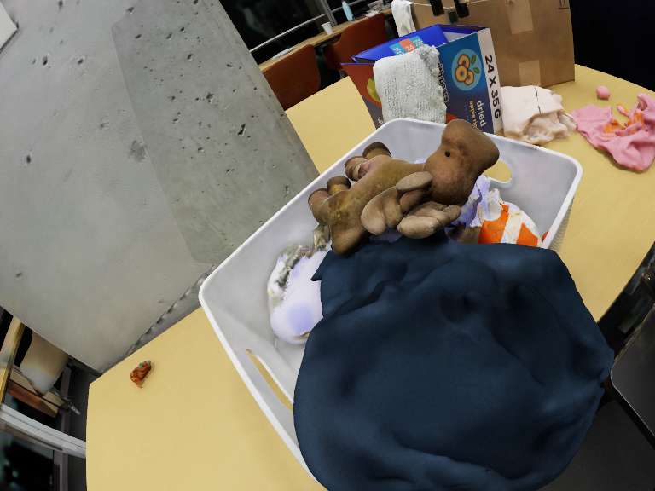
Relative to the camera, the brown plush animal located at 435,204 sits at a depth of 0.242 m.
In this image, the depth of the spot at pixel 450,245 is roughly 0.239 m.
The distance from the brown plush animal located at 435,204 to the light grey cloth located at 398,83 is 0.283 m.
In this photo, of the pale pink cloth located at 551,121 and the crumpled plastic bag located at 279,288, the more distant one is the pale pink cloth.
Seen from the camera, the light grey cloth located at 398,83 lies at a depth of 0.424 m.
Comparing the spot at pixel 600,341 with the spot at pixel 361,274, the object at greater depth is the spot at pixel 361,274.
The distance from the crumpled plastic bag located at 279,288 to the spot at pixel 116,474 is 0.526 m.
